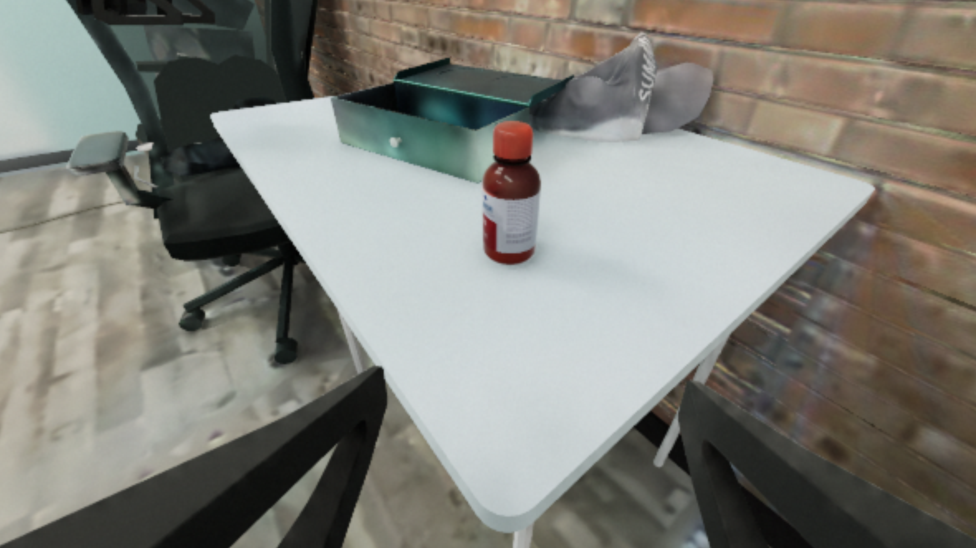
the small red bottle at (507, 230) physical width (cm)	4.4
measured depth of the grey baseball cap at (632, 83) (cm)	54.5
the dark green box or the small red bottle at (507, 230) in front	small red bottle
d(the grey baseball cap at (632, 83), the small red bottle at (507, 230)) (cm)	37.1
